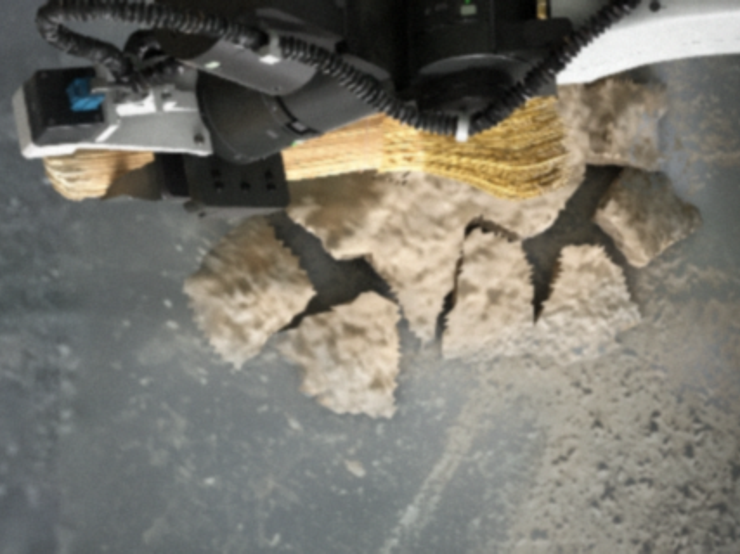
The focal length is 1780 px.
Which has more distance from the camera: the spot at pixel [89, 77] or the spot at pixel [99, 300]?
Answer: The spot at pixel [99, 300]
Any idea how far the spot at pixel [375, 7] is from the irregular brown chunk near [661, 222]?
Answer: Approx. 348 millimeters
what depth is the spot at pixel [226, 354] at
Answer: Approx. 1039 millimeters
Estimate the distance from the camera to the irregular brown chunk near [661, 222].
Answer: Approx. 1080 millimeters
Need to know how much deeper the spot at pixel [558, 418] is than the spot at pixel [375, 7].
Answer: Approx. 275 millimeters
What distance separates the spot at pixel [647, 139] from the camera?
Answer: Approx. 1095 millimeters
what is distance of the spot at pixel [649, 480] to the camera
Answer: Approx. 1068 millimeters
